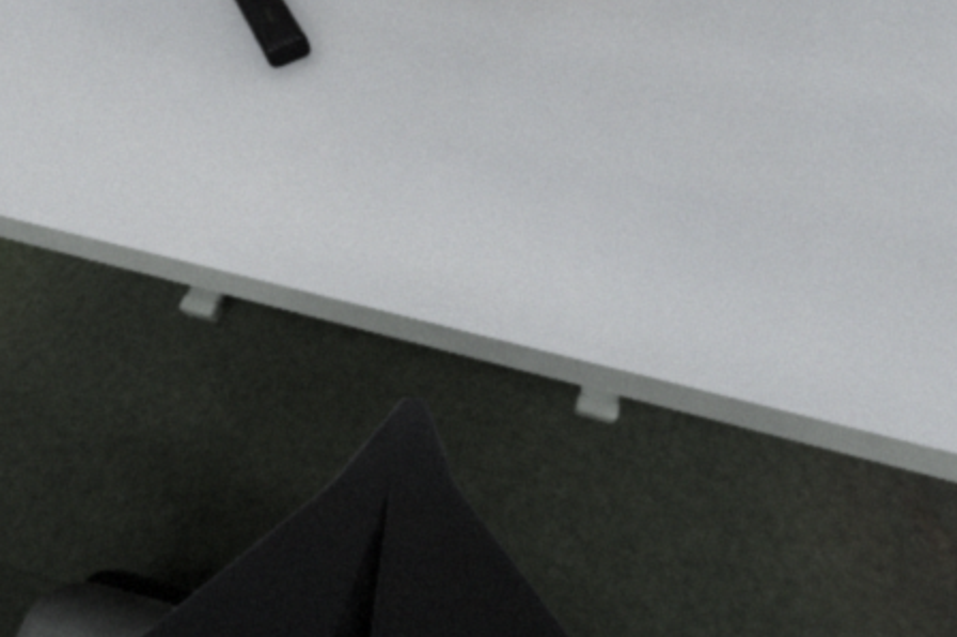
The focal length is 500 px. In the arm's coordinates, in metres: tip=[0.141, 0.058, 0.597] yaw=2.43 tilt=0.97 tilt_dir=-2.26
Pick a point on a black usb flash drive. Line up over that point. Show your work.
Black usb flash drive: at (289, 48)
Spot straight below the gripper: (461, 536)
Gap right in the image: about -0.060 m
Gap up in the image: about 0.158 m
Image right, in the arm's axes = (cos(yaw), sin(yaw)) = (cos(2.43), sin(2.43)) = (-0.757, 0.653)
Image up, in the arm's axes = (-sin(yaw), cos(yaw)) = (-0.653, -0.757)
Move = gap right * image right + gap up * image up = -0.060 * (-0.757, 0.653) + 0.158 * (-0.653, -0.757) = (-0.058, -0.159) m
Goal = tip + move = (0.141, 0.058) + (-0.058, -0.159) = (0.083, -0.101) m
Distance to move = sqrt((-0.058)^2 + (-0.159)^2) = 0.169 m
Lined up to begin with (within 0.02 m)? 0.169 >= 0.02, so no
